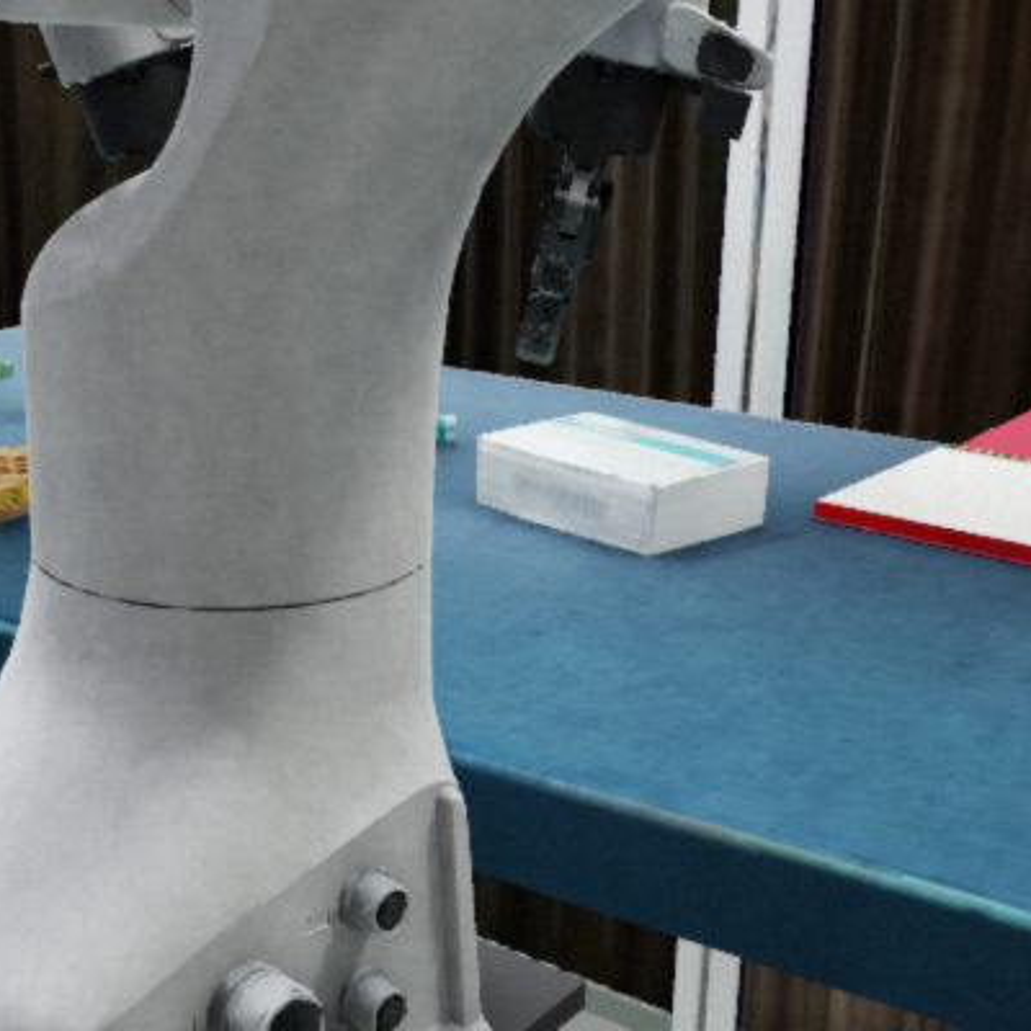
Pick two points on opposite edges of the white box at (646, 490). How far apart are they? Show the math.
Actual size ≈ 16.4 cm
Edges: (477, 448), (762, 519)
Size in the image = √((762 − 477)² + (519 − 448)²) = 294 px
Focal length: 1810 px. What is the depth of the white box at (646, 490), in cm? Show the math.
Distance = focal length × actual size ÷ size in the image = 1810 × 16.4 ÷ 294 = 101.0 cm
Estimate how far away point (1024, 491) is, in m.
1.04
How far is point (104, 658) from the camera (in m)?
0.46
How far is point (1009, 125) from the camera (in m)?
1.40
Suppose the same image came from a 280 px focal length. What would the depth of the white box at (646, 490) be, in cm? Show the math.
Distance = focal length × actual size ÷ size in the image = 280 × 16.4 ÷ 294 = 15.6 cm
